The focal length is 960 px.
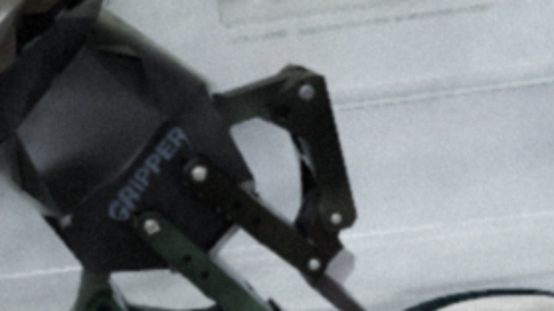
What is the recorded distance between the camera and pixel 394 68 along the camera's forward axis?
1.614 feet

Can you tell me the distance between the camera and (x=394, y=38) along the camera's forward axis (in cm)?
49.3

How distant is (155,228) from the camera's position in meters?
0.332

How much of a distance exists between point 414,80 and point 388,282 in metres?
0.118

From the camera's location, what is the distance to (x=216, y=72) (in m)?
0.483

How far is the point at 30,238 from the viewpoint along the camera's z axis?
541 millimetres

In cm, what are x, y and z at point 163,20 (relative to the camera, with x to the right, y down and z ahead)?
(-5.7, -6.7, 48.2)

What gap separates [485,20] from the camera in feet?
1.633

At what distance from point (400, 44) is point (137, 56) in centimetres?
20.8

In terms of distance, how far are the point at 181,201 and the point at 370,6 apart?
0.634 ft

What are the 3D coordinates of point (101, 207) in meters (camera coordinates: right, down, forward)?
(-0.061, 0.018, 0.333)

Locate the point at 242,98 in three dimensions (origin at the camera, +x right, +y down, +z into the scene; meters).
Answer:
(-0.013, -0.020, 0.344)

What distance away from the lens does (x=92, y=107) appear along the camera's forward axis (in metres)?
0.304

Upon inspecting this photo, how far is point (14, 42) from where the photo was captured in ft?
0.967

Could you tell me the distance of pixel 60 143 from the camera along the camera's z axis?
0.995 ft

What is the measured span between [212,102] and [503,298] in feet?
0.631
